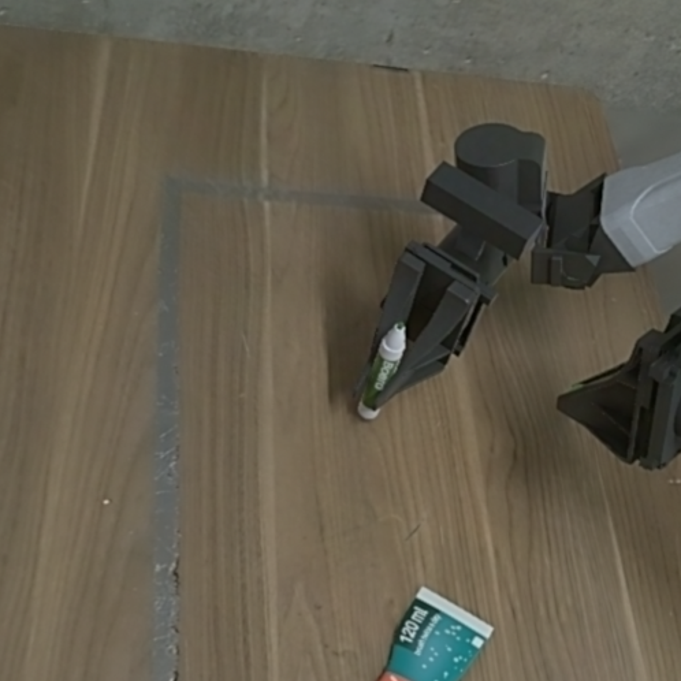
Point [131, 413] has a depth from the camera of 93 cm.
Straight-line distance, point [101, 148] to point [133, 670]: 55 cm.
The straight-line distance between point [253, 249] and point [264, 372] is 15 cm.
Between point [487, 313] and point [133, 670], the more distant from the lens is point [487, 313].
The depth of point [253, 249] is 108 cm.
Measured from the camera, point [264, 372] is 98 cm away.
The camera sees point [101, 148] at a depth of 113 cm.
The distance between the lens and point [528, 502] is 95 cm.
